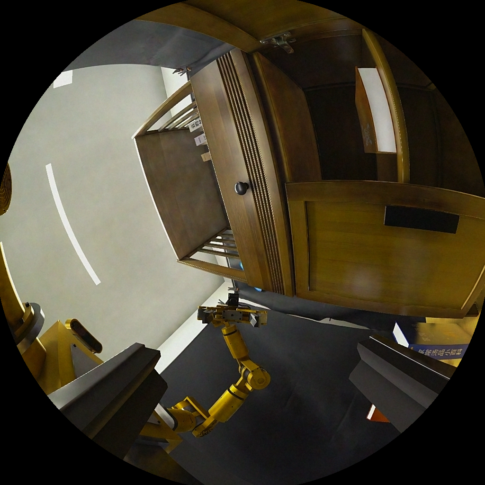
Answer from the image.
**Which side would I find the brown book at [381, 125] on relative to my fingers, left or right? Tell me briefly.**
Right!

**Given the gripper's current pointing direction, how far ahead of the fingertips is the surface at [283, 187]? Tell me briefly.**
214 millimeters.

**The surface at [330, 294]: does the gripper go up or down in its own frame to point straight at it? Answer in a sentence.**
You'd move down.

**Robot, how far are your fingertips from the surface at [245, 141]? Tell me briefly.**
About 311 millimeters.

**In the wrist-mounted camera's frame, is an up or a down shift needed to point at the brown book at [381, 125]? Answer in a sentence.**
Go up.

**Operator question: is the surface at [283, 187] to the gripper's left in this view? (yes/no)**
no

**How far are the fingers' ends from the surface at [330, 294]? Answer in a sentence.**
It measures 337 millimeters.

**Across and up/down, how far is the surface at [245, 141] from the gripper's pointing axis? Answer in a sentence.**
It's 3 millimeters left and 252 millimeters up.

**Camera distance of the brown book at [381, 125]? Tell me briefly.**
Roughly 161 millimeters.

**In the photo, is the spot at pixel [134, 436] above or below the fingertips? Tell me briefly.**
The spot at pixel [134, 436] appears below the fingertips in the photo.

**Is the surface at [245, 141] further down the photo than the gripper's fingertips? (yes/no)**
No.

